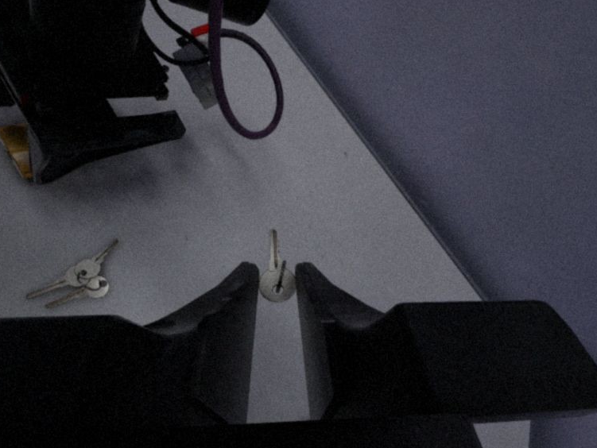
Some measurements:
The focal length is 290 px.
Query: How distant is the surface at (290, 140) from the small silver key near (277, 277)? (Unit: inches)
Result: 13.6 inches.
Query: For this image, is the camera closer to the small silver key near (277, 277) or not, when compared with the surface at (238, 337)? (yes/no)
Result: No.
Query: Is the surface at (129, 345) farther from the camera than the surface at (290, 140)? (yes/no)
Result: No.
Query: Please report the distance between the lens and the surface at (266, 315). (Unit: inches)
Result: 12.7 inches.
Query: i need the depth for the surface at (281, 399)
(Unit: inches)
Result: 11.7 inches.
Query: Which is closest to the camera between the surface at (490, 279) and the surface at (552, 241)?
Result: The surface at (552, 241).
